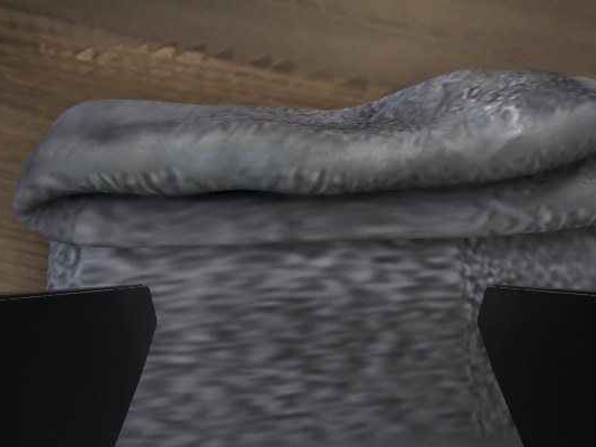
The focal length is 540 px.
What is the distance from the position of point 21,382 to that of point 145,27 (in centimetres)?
16.4

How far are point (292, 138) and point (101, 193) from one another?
0.06 metres

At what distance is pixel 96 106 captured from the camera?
15.6 centimetres

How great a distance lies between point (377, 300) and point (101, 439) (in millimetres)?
79

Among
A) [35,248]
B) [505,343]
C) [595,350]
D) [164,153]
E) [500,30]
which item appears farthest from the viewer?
[500,30]

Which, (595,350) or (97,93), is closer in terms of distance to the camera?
(595,350)

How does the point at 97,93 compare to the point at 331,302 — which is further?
the point at 97,93

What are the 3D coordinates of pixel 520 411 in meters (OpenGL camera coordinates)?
(0.042, -0.035, -0.100)

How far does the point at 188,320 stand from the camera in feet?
0.48

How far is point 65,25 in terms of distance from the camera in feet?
0.67

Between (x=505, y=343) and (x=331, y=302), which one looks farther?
(x=331, y=302)

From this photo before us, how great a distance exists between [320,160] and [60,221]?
0.07 m

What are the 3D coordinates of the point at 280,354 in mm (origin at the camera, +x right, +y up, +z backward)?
(-5, -35, -143)

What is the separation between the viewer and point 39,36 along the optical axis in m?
0.20

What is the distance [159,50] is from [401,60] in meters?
0.09

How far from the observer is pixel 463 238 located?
152 millimetres

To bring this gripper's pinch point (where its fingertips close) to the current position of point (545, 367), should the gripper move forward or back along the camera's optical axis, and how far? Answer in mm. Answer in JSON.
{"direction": "back", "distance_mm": 31}

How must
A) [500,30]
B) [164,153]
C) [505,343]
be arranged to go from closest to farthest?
[505,343] < [164,153] < [500,30]

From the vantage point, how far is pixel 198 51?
0.650 ft

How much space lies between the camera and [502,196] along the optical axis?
14.9cm

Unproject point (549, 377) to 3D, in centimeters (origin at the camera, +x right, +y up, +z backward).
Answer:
(4.2, -2.5, -8.8)

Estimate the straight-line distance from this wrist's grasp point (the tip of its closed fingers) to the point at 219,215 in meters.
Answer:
0.04

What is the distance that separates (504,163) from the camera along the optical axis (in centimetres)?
14.0

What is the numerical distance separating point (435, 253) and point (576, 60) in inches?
4.04

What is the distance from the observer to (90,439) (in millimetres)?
90

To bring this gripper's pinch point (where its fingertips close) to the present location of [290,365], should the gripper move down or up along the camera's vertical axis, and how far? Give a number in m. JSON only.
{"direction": "down", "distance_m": 0.020}

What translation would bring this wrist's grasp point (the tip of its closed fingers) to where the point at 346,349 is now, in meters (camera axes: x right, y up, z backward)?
(0.008, -0.016, -0.022)
